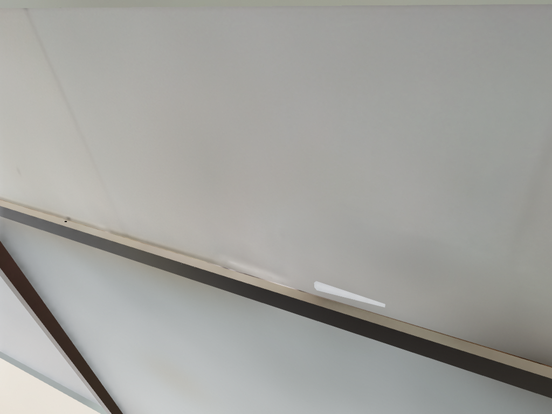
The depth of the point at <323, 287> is 38.7 centimetres.
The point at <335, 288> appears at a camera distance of 38.2 centimetres.
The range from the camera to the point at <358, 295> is 37.3 centimetres.
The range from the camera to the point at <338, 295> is 38.6 centimetres.
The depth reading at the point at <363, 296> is 37.1 centimetres.
